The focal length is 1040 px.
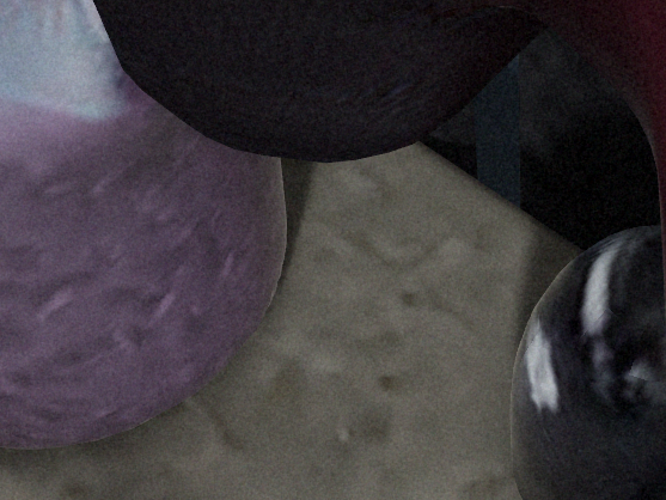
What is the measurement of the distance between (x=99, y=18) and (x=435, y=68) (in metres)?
0.041

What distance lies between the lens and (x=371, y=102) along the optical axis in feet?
0.399

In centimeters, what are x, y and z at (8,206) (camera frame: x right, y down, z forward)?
(-4.4, -0.6, 14.2)

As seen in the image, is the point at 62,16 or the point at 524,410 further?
the point at 524,410

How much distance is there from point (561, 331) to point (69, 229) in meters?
0.077

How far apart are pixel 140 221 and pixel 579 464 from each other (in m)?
0.081

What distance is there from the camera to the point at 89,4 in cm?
12.3

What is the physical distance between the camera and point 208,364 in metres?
0.216

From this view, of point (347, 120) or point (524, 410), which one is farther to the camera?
point (524, 410)

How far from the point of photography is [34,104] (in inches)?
4.99

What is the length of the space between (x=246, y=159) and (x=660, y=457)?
3.47 inches

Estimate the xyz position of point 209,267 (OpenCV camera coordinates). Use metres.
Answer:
(-0.023, 0.003, 0.195)

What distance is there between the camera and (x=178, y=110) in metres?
0.126

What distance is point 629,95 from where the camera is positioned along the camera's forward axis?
86 millimetres

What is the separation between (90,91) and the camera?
12.8 centimetres

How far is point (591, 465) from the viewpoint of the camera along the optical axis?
164 millimetres

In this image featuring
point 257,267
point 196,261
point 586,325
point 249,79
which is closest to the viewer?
point 249,79

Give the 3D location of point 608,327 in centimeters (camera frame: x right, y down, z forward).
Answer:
(4.1, 1.1, 15.4)

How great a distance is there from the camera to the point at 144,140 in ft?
0.475

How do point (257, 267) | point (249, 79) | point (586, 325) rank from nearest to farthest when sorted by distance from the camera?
1. point (249, 79)
2. point (586, 325)
3. point (257, 267)

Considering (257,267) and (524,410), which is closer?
(524,410)

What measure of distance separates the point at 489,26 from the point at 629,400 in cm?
6.8
